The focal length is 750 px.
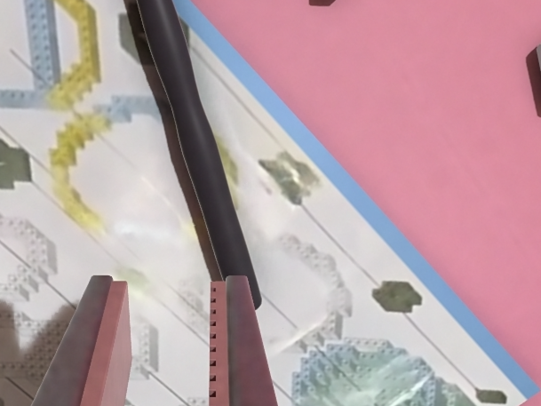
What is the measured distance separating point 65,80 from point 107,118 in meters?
0.02

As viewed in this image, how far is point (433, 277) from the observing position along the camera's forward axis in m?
0.25

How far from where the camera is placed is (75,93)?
0.22 m

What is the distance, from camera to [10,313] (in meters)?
0.24

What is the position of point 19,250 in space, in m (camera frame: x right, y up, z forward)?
(-0.081, -0.015, 0.236)

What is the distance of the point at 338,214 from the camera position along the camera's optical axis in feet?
0.79

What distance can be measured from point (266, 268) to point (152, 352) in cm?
4.9

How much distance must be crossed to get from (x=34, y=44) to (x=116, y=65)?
0.079 feet

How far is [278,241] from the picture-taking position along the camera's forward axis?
0.791ft

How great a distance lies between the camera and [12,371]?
250 mm

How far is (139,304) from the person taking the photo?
24.4 centimetres

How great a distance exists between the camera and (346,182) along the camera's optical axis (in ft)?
0.78

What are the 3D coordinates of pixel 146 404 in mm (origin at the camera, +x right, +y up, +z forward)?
(-44, -71, 257)

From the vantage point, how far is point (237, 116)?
0.748 ft

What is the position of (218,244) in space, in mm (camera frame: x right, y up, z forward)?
(-16, -13, 230)
